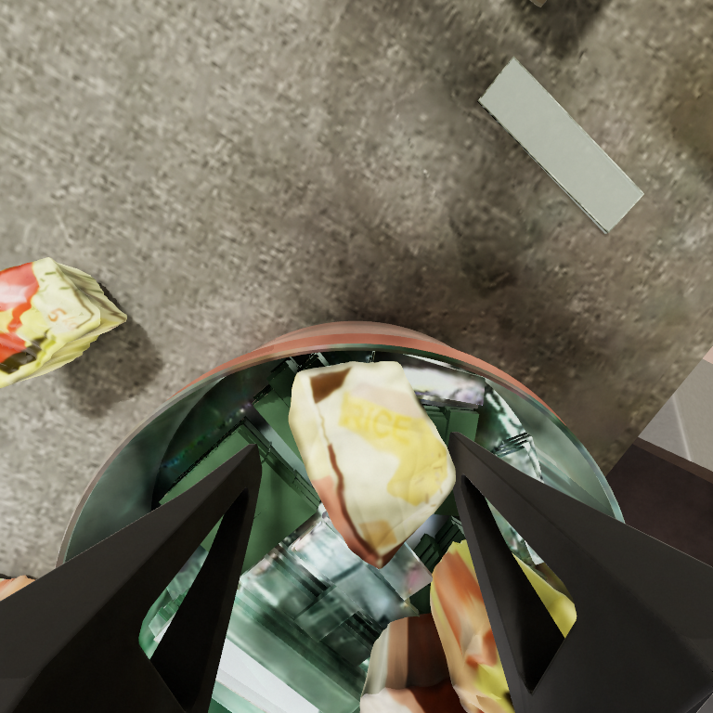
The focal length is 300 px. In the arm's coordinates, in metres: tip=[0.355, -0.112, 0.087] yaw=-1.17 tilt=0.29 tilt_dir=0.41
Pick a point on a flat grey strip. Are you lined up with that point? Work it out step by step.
Flat grey strip: pixel (520, 100)
Spot straight below the gripper: (353, 436)
Gap right in the image ≈ 0.086 m
Gap up in the image ≈ 0.151 m
Image right, in the arm's axes = (cos(yaw), sin(yaw)) = (cos(-1.17), sin(-1.17)) = (0.390, -0.921)
Image up, in the arm's axes = (-sin(yaw), cos(yaw)) = (0.921, 0.390)
Move = gap right · image right + gap up · image up = 0.086 · (0.390, -0.921) + 0.151 · (0.921, 0.390) = (0.173, -0.020) m
Target = tip + move = (0.355, -0.112) + (0.173, -0.020) = (0.528, -0.132) m
Length of the move = √(0.173² + (-0.020)²) = 0.174 m
Lined up (within 0.02 m)? 0.174 ≥ 0.02, so no
